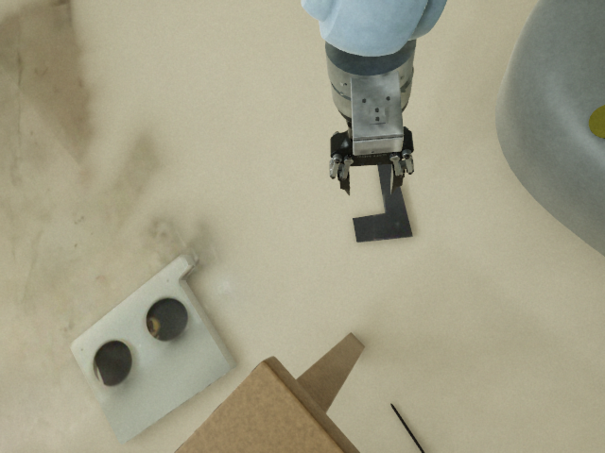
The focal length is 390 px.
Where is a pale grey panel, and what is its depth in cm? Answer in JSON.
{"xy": [141, 343], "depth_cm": 75.7}
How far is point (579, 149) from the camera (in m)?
0.446
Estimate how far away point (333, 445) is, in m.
0.241
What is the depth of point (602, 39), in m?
0.434
